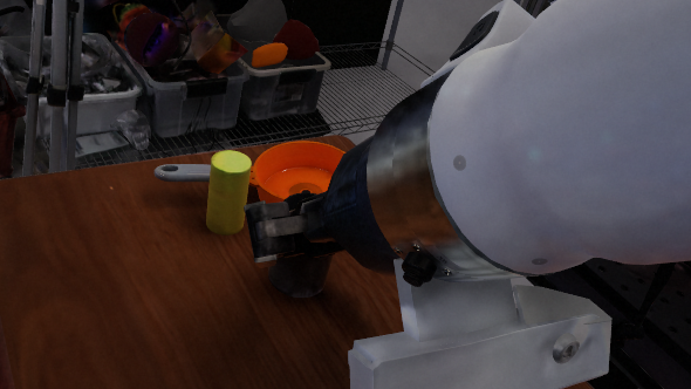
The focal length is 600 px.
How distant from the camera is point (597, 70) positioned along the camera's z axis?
0.476ft

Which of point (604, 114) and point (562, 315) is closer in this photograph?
point (604, 114)

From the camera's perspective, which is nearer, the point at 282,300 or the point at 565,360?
the point at 565,360

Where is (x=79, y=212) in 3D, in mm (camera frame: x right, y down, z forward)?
(-203, 14, 457)

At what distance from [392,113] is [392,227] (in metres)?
0.048

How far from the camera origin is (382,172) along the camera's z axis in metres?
0.237

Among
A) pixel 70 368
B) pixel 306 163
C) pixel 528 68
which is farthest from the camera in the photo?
pixel 306 163

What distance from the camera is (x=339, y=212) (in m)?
0.288

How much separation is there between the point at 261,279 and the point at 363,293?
76 millimetres

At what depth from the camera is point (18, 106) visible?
147.4cm

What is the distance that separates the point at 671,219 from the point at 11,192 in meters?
0.459

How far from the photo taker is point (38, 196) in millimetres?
463

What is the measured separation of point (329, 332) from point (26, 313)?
19.3 cm

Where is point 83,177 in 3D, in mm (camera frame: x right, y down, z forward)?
(-214, -14, 492)

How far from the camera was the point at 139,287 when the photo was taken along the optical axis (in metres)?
0.409

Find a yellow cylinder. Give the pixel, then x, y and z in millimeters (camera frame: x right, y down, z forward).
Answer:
[233, 176], at (-81, -13, 437)

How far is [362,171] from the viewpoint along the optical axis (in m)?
0.267

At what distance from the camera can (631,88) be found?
0.138 metres
